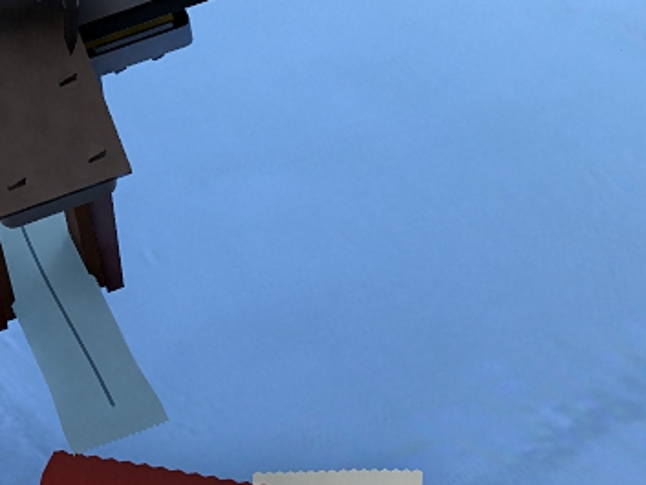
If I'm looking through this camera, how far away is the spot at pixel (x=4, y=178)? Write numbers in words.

Seven hundred ninety-two millimetres

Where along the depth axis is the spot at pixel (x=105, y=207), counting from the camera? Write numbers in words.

Eight hundred seventy-five millimetres

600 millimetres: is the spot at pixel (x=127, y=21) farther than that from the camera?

Yes

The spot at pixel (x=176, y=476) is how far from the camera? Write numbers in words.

Nine hundred twenty-eight millimetres

